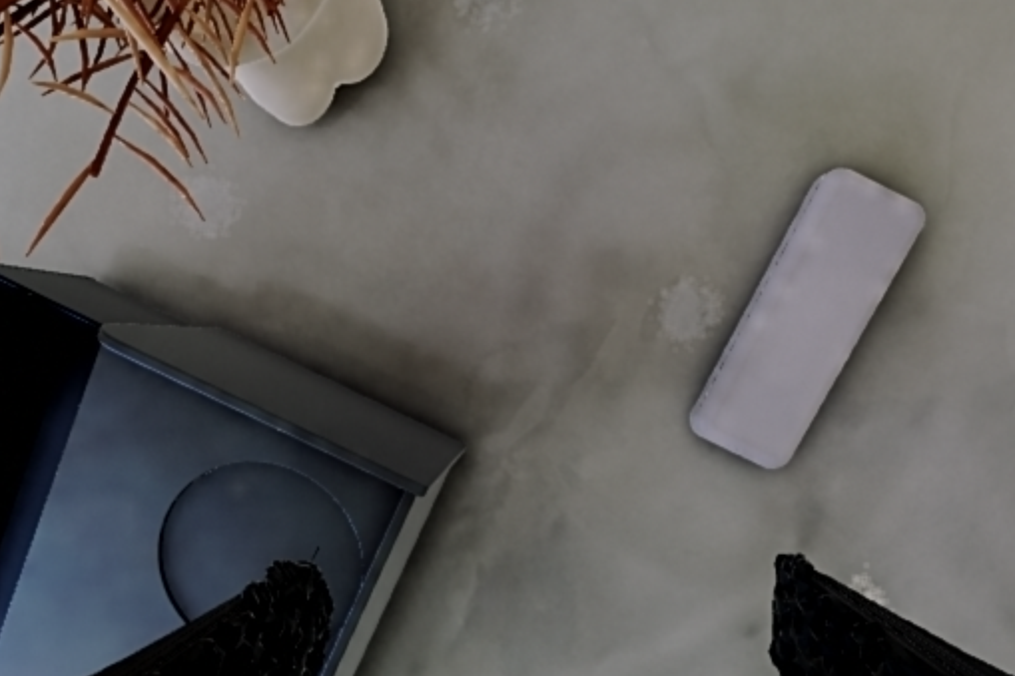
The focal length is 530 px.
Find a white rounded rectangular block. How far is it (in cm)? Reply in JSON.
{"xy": [854, 226], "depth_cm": 23.4}
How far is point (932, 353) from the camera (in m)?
0.257
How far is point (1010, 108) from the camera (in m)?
0.241
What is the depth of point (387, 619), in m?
0.289
